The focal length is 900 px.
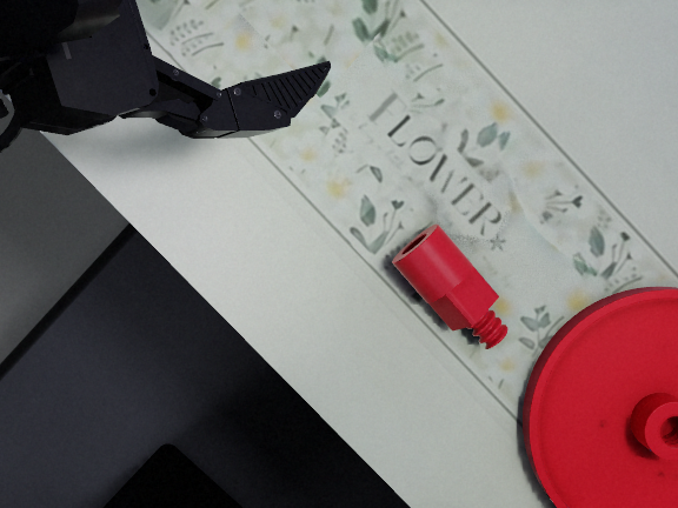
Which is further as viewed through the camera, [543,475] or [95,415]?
[95,415]

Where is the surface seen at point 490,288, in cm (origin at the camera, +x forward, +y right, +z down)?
(64.0, 10.7, 2.5)

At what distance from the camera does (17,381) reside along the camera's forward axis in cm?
108.9

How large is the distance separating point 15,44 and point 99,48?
0.059 m

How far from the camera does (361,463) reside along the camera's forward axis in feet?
3.640

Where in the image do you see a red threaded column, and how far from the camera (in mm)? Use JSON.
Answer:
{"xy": [440, 280], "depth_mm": 625}

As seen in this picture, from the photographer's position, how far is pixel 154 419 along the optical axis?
3.601 ft

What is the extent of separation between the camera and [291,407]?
3.614 feet

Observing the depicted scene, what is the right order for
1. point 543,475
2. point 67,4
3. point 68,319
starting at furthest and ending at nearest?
point 68,319 > point 543,475 > point 67,4

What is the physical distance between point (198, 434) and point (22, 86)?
2.415 feet

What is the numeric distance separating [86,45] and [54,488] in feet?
2.694

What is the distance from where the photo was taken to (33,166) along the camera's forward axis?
1.382 m

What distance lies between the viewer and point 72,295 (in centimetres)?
108.5

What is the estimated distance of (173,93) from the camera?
1.545ft

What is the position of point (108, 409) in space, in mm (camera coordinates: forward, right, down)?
(1095, -282, 191)

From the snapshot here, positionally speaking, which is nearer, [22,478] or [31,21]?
[31,21]

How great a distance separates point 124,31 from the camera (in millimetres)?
428

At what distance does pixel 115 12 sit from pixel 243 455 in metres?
0.835
